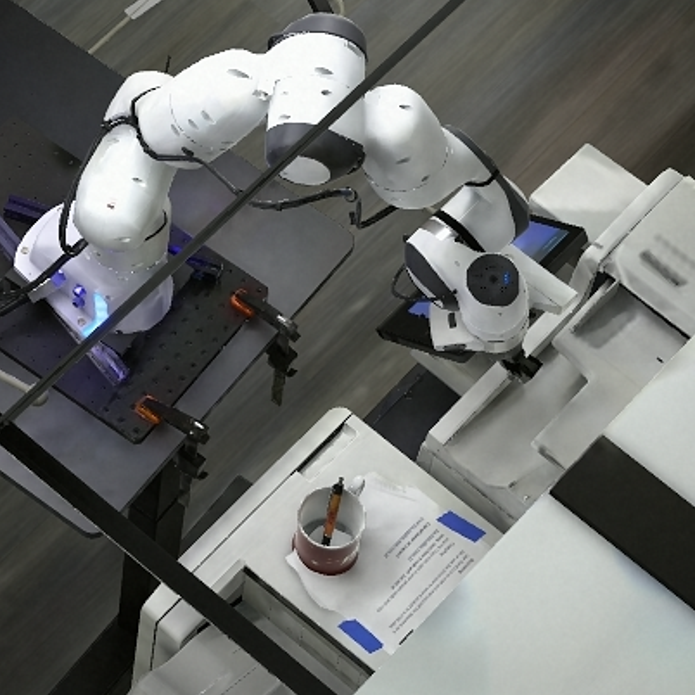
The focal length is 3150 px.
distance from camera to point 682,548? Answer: 340 cm
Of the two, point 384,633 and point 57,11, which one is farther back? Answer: Point 57,11
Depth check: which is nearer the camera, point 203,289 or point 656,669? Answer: Point 656,669
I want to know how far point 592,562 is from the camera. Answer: 339 cm
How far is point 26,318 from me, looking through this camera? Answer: 431 cm
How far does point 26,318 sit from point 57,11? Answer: 164 cm
